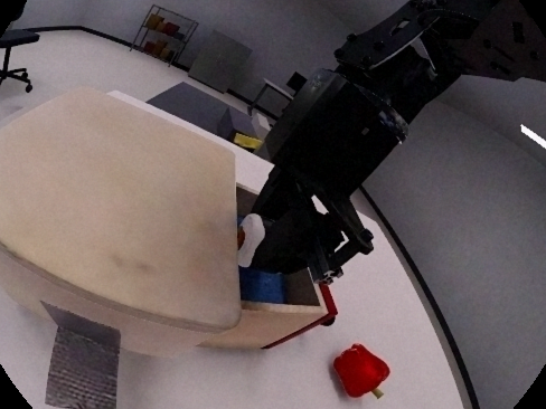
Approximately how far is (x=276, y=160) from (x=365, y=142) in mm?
40

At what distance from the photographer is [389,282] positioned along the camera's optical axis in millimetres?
444

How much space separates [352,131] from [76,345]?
20.9 cm

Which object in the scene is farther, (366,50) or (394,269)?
(394,269)

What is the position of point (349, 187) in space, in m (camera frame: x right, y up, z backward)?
(0.038, 0.008, -0.103)

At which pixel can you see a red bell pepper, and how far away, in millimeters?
(356, 365), 172 millimeters

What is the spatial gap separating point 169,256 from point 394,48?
12.9cm

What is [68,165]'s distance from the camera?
70 mm

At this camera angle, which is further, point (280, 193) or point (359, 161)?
point (280, 193)

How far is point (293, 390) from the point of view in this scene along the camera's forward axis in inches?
5.98

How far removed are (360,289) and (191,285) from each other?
0.351 meters

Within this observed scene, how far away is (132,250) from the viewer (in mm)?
70

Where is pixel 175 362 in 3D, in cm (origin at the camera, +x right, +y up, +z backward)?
(-7.3, -11.9, -12.2)

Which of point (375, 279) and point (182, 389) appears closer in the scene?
point (182, 389)

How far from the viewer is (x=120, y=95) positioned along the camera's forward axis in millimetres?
335

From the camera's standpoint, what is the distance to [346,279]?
345 millimetres

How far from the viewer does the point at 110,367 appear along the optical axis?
0.293ft

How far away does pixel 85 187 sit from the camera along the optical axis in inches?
2.80

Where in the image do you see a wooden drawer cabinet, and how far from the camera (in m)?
(78, 237), 0.057 m
